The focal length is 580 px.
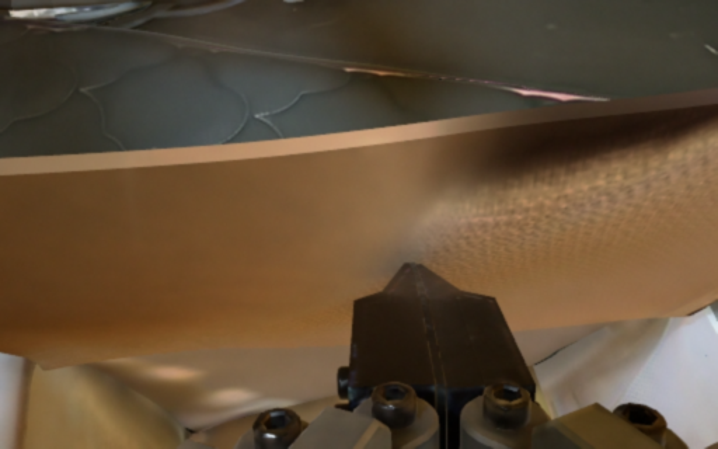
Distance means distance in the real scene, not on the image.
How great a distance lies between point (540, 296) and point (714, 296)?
6.6 centimetres

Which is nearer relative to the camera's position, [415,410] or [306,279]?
[415,410]

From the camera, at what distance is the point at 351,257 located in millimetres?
128

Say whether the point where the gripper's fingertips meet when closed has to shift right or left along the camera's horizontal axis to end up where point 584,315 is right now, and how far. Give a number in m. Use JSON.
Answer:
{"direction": "right", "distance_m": 0.063}

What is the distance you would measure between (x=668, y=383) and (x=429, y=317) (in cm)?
21.4

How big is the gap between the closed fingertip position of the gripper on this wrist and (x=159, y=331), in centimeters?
7.5

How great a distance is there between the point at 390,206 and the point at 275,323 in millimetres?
61

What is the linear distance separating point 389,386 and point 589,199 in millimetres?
71

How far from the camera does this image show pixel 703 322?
0.213m

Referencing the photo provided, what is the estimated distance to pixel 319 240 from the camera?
12.1 cm

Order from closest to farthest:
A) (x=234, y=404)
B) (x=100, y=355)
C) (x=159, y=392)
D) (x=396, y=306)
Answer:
(x=396, y=306) < (x=100, y=355) < (x=159, y=392) < (x=234, y=404)

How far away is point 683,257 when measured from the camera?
153mm

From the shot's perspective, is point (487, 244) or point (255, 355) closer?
point (487, 244)

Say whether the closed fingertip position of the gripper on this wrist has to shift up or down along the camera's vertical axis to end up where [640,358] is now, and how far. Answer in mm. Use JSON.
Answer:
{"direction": "down", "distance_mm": 52}

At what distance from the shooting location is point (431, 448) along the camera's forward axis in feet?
0.209

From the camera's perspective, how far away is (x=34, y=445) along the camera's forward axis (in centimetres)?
19.9

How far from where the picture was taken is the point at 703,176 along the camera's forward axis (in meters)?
0.117

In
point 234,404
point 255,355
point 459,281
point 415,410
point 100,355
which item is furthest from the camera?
point 234,404

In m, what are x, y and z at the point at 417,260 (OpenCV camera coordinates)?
(0.013, 0.008, 0.131)

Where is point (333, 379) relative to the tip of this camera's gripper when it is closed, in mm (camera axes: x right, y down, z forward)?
(-27, 80, 205)

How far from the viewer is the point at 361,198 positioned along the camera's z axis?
0.112 meters

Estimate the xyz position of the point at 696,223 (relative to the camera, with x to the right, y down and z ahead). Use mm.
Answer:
(78, 0, 135)

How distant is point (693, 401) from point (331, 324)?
16.6 centimetres

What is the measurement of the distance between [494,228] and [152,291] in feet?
0.253

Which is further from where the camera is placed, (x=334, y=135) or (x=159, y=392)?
(x=159, y=392)

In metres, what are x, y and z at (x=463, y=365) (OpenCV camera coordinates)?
(0.014, 0.019, 0.078)

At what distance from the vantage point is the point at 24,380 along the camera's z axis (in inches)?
7.67
